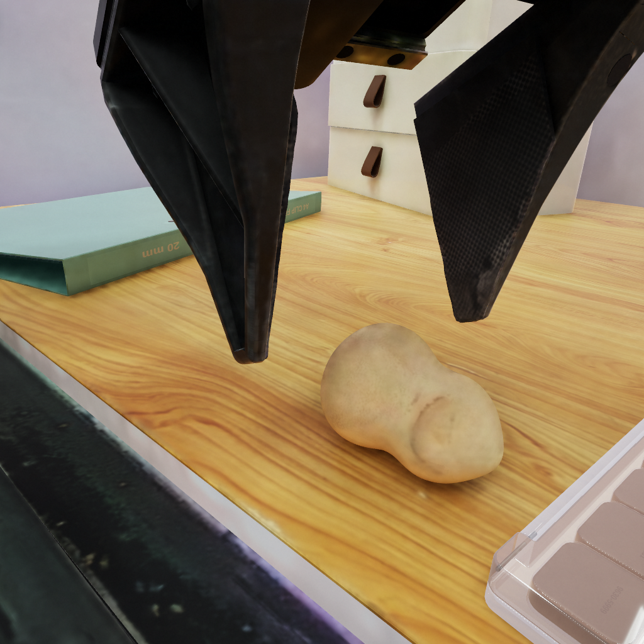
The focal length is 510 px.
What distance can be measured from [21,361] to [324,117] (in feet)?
2.40

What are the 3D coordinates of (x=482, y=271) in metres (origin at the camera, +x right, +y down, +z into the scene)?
(0.050, -0.016, 0.161)

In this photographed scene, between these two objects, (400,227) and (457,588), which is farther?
(400,227)

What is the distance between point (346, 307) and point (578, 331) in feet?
0.39

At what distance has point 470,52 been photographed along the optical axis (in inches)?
18.05

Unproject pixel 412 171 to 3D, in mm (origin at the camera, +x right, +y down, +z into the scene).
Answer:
(97, -160, 548)

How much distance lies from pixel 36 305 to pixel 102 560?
0.17 meters

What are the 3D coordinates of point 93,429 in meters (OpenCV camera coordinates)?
(-0.083, 0.039, 0.187)

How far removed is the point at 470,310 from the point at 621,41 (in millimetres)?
81

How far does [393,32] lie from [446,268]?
0.248 ft

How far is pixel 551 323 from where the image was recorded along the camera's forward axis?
0.27 metres

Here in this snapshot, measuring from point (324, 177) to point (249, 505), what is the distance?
72.9 cm

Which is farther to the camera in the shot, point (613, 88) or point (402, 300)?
point (402, 300)

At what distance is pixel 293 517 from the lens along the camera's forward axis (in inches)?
5.30

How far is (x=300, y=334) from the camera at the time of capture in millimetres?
243

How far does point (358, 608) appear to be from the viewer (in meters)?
0.11

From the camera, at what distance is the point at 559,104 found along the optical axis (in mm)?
133

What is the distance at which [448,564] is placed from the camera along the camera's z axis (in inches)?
4.83

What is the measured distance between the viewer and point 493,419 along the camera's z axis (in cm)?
13.8

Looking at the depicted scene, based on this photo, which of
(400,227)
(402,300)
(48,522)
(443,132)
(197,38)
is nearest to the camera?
(197,38)

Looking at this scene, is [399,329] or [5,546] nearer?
[5,546]

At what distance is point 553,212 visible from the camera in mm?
575

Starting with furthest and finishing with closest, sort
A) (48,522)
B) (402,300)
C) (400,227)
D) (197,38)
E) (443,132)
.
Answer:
(400,227) → (402,300) → (443,132) → (48,522) → (197,38)
